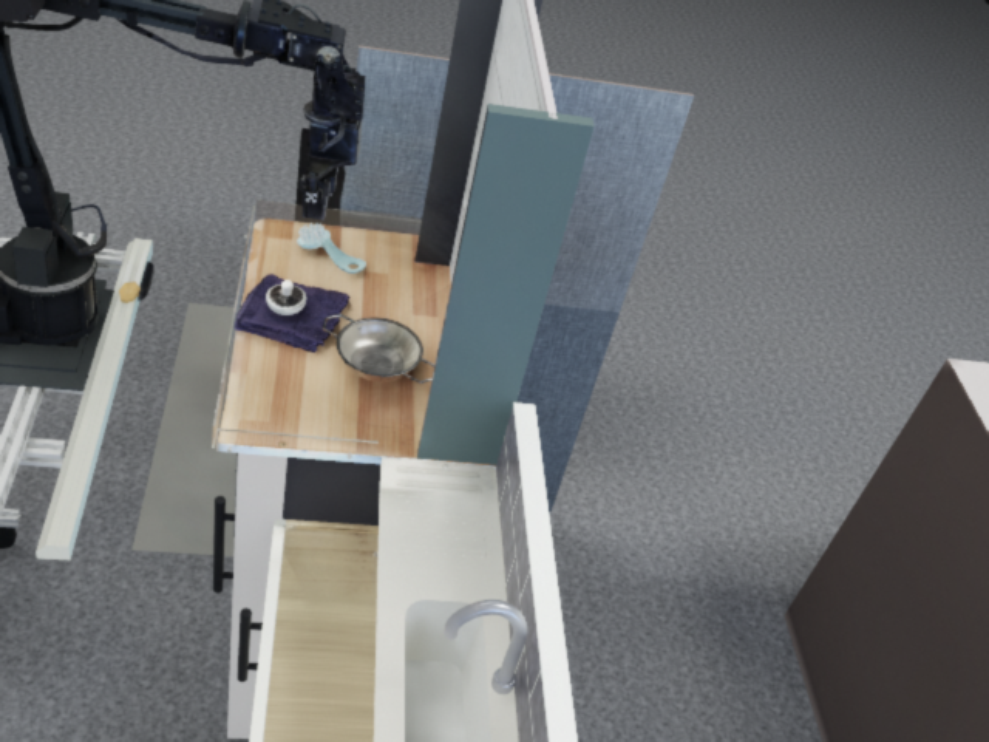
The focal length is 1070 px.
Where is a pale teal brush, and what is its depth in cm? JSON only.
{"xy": [309, 235], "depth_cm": 134.1}
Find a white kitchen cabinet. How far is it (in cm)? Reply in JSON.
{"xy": [265, 673], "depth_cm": 103.4}
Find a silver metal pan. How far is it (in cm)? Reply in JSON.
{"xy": [401, 350], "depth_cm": 122.5}
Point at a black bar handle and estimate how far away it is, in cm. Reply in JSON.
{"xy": [218, 507], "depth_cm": 118.9}
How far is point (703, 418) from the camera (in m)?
2.159
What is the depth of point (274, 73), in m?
2.848
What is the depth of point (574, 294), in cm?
152.2
